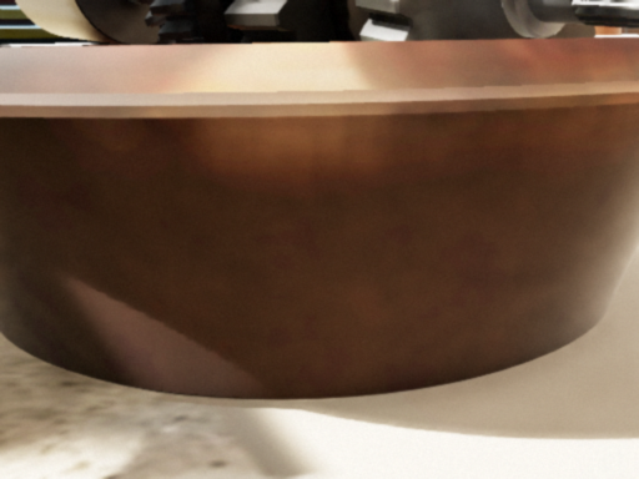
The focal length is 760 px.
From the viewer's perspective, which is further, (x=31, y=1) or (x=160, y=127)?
(x=31, y=1)

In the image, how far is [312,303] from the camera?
0.784 ft

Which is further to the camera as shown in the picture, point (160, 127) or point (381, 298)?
point (381, 298)

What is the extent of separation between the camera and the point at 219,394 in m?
0.26

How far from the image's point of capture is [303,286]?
0.23 metres

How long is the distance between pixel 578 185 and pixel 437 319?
0.205 ft

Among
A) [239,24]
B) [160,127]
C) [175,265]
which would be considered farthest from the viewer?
[239,24]

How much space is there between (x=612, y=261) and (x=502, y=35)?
97 millimetres

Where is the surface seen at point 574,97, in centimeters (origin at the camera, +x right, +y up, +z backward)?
(6.3, 3.5, -18.9)

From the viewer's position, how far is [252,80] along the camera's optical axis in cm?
17.7

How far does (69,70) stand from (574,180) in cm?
15.4

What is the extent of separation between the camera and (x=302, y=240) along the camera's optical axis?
0.741 feet

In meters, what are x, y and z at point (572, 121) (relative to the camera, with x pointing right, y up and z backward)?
(0.075, 0.035, -0.227)

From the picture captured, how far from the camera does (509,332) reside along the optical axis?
0.27 meters

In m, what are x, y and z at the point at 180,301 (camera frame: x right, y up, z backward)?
(-0.044, -0.020, -0.242)

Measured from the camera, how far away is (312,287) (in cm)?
23.5

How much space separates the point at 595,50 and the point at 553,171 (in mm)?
50

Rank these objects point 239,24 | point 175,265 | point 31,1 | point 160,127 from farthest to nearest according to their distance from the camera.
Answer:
point 31,1 → point 239,24 → point 175,265 → point 160,127

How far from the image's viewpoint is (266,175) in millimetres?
214

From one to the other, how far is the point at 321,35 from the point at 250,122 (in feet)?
0.33

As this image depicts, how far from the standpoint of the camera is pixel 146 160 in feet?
0.71

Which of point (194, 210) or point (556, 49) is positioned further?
point (194, 210)
